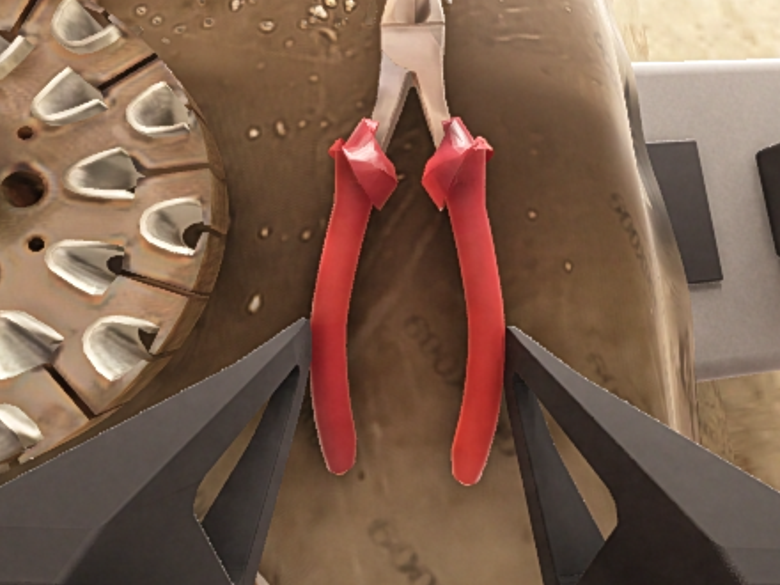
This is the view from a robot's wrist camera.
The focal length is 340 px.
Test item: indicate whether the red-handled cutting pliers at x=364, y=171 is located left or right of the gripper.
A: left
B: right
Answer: A
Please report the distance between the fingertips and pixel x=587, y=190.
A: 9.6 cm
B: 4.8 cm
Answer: A
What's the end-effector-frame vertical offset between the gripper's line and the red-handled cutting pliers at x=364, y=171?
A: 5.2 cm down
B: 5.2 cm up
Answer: B
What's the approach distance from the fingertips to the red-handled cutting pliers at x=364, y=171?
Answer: 1.9 cm
